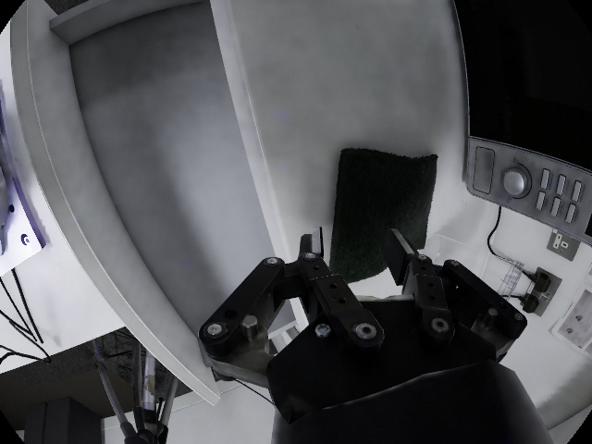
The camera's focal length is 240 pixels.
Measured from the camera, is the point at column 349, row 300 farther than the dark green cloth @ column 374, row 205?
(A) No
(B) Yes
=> (A)
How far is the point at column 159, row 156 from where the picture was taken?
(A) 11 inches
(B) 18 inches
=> (A)
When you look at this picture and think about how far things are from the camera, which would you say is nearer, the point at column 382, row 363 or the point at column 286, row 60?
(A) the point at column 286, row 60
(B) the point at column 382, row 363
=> (B)
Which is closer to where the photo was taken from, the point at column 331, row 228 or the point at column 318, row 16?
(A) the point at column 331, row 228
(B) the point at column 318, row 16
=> (B)
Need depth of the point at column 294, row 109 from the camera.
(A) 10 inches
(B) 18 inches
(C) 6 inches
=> (C)
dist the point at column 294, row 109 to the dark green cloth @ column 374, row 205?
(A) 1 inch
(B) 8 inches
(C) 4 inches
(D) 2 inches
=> (C)
